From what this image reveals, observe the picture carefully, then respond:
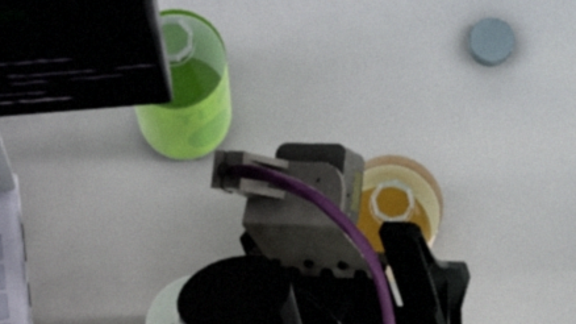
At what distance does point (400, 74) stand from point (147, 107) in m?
0.227

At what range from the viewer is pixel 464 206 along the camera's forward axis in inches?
58.74

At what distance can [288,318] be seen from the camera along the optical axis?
3.390ft

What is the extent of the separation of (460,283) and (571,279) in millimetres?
282

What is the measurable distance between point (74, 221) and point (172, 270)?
77 mm

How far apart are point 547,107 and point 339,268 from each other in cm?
43.0

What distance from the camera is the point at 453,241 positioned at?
1487 mm

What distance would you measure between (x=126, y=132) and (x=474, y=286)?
26.4 cm

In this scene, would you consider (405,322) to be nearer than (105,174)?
Yes

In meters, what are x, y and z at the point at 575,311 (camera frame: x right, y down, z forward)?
(0.198, 0.103, 1.477)

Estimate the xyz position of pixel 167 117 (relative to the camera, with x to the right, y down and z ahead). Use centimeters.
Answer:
(-7.7, -2.8, 137.0)

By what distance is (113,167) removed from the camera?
1.497m

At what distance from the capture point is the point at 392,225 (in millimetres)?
1126

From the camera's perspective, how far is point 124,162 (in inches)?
58.96

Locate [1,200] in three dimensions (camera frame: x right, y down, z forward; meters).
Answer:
(-0.181, 0.025, 1.362)

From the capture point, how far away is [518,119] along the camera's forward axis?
1505 mm

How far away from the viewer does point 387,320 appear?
1.003 meters

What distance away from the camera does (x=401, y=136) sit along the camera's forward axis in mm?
1502

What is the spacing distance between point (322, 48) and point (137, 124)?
14.1 centimetres
